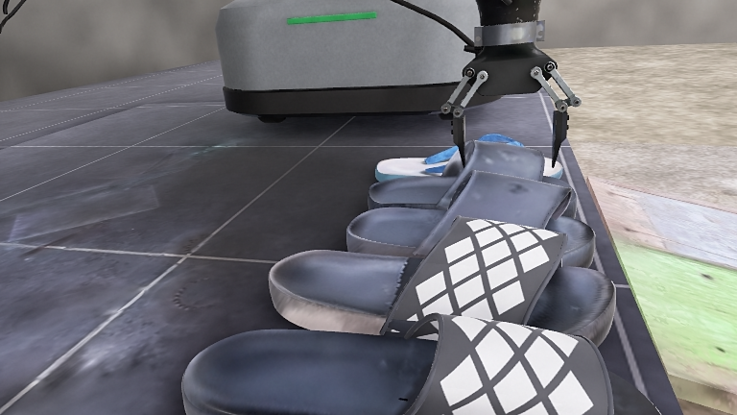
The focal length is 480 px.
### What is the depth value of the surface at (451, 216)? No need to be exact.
17 inches.

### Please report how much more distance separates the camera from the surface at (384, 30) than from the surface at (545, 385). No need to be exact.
23 inches.

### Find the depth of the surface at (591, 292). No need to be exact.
14 inches.

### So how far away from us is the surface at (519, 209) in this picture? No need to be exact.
17 inches.

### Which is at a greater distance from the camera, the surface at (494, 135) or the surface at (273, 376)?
The surface at (494, 135).

